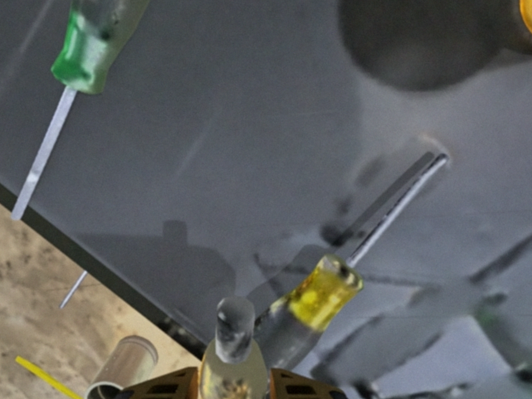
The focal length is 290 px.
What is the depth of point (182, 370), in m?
0.128
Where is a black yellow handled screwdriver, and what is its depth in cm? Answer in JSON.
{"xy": [318, 292], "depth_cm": 17.0}
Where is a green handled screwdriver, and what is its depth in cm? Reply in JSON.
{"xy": [99, 32], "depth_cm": 15.2}
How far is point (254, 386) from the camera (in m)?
0.106
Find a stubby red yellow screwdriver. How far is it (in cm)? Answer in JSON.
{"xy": [227, 381], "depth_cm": 10.4}
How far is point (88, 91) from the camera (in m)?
0.166
